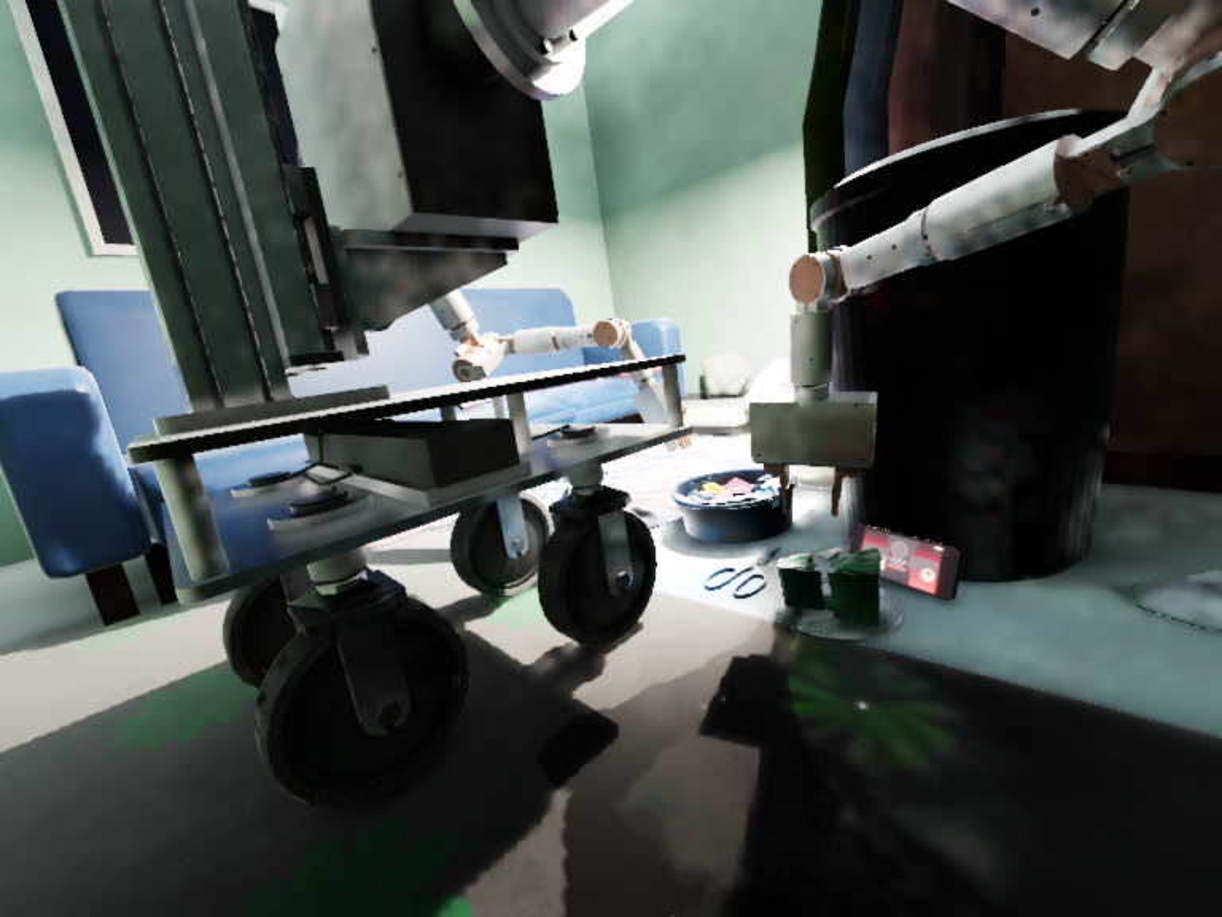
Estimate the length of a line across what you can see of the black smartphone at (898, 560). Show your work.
Actual size ≈ 15.4 cm
Endpoints: (851, 548), (960, 576)
Size in the image = √((960 - 851)² + (576 - 548)²) = 113 px
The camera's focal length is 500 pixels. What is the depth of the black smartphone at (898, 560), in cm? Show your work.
Depth = focal length × actual size / size in the image = 500 × 15.4 / 113 = 68.1 cm
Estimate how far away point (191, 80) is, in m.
0.44
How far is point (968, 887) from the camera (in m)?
0.34
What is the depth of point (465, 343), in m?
1.10
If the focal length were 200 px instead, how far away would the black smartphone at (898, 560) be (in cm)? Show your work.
Depth = focal length × actual size / size in the image = 200 × 15.4 / 113 = 27.3 cm
